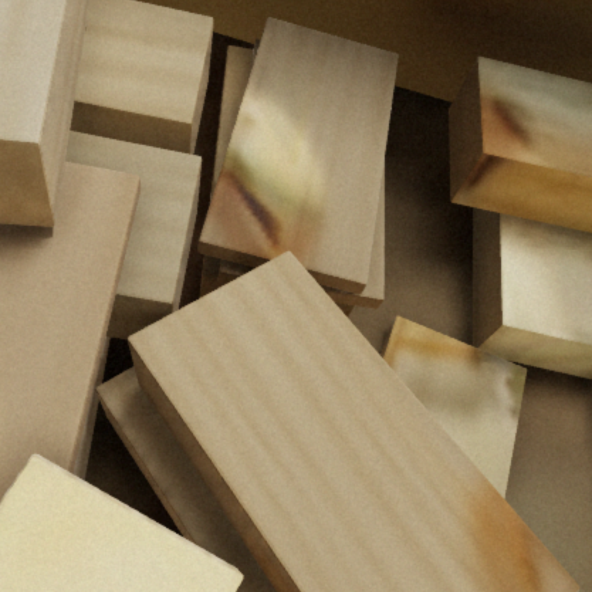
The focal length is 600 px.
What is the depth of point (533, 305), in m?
0.197
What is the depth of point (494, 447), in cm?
18.9
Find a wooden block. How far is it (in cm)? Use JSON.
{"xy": [446, 584], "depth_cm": 11.9}
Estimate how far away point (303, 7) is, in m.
0.239
